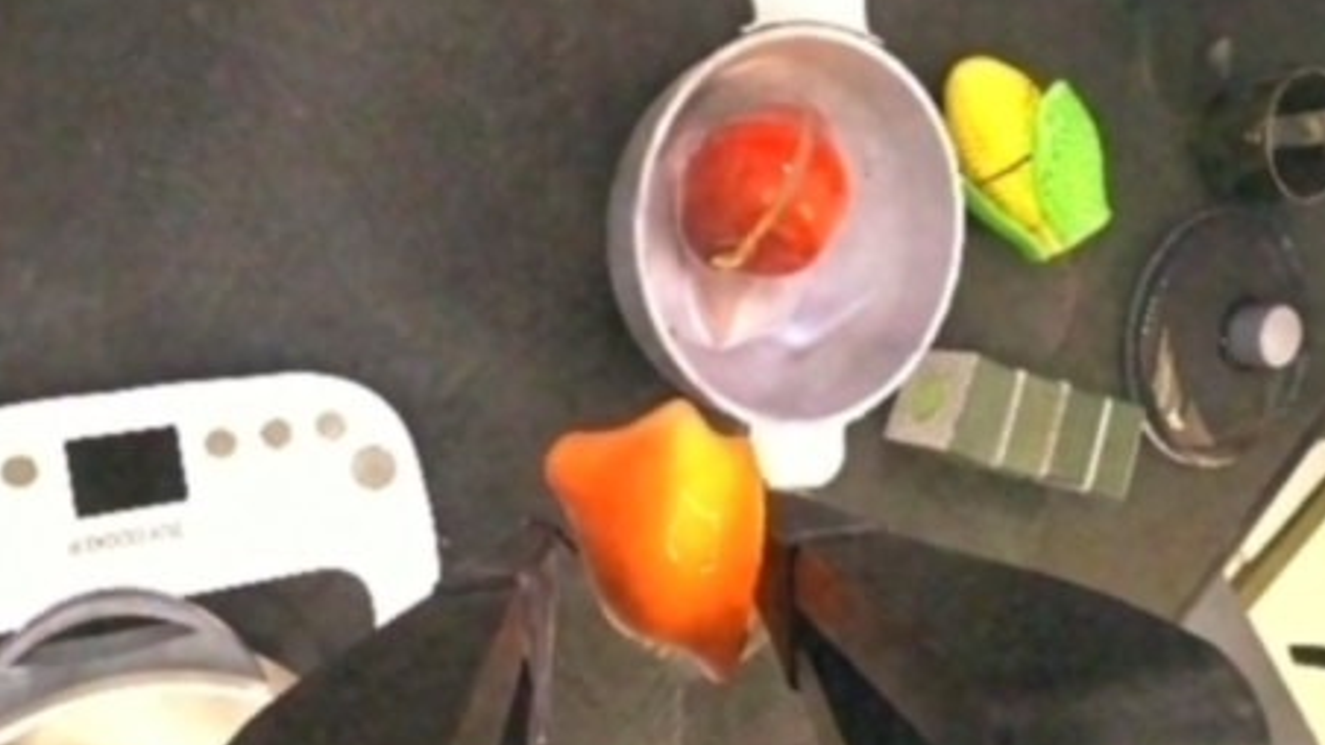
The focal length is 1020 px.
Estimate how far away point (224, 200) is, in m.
0.291
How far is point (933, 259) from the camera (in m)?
0.338
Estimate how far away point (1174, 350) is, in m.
0.436
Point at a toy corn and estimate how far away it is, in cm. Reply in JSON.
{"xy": [1012, 192], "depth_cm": 36.8}
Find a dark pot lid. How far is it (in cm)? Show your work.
Position in the image: (1206, 327)
Edges: (1218, 211), (1218, 463)
Size in the image = 463 - 211 = 252 px
Physical size ≈ 11.1 cm
Distance = focal length * physical size / size in the image = 1020 * 11.1 / 252 = 44.9 cm
